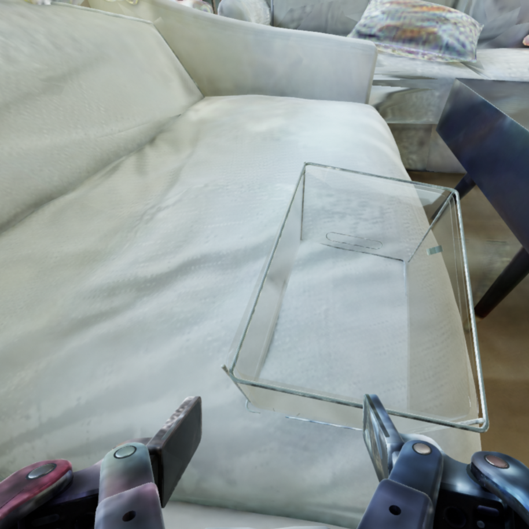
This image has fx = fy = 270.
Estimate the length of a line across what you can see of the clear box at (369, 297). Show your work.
Real size ≈ 20.3 cm
Endpoints: (350, 426), (387, 176)
Size in pixels = √((387 - 350)² + (426 - 176)²) = 253 px
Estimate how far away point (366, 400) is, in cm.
12.1
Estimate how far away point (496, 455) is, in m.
0.080
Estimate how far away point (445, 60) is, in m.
1.004
